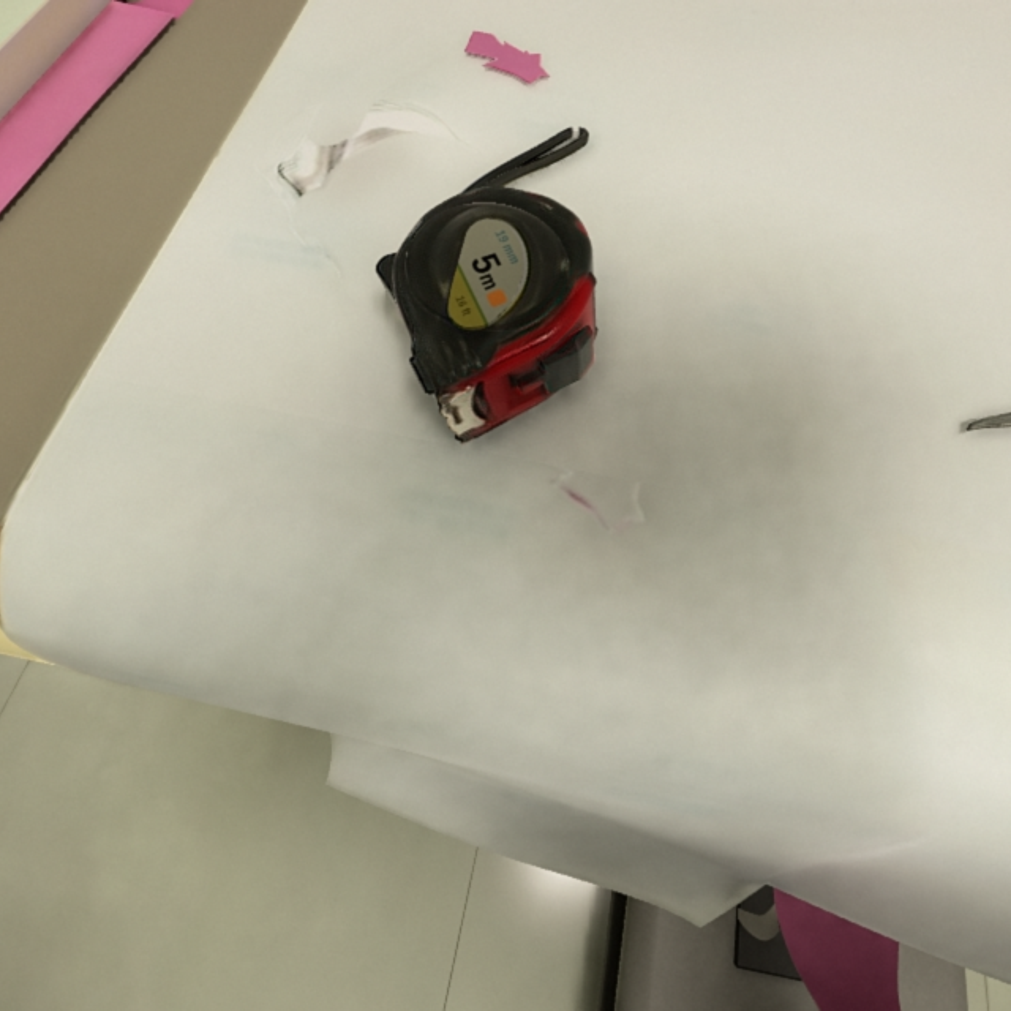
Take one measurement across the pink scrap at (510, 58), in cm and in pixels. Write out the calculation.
Physical size: about 4.7 cm
Opposite edges: (469, 42), (549, 75)
Size in pixels = sqrt((549 - 469)^2 + (75 - 42)^2) = 87 px
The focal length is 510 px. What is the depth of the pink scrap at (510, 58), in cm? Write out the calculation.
Depth = focal length * physical size / size in pixels = 510 * 4.7 / 87 = 27.6 cm
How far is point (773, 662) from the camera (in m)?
0.170
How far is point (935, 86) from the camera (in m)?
0.280
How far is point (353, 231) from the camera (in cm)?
22.1
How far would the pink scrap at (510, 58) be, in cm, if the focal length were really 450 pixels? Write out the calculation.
Depth = focal length * physical size / size in pixels = 450 * 4.7 / 87 = 24.3 cm
